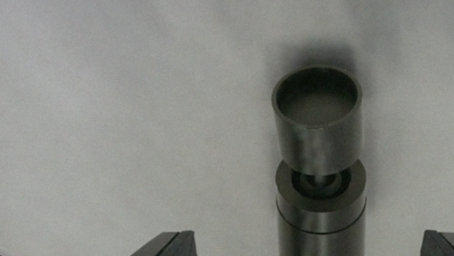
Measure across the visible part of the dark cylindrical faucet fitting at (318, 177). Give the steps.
Real size ≈ 2.6 cm
Edge pixels: (275, 179), (366, 175)
Apparent size = √((366 - 275)² + (179 - 175)²) = 91 px
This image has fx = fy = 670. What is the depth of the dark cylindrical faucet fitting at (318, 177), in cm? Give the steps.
Depth = focal length · real size / apparent size = 670 · 2.6 / 91 = 19.1 cm
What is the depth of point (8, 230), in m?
0.237
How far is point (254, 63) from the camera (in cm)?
18.3
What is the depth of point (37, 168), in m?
0.213
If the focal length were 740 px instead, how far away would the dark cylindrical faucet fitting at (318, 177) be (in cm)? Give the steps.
Depth = focal length · real size / apparent size = 740 · 2.6 / 91 = 21.1 cm
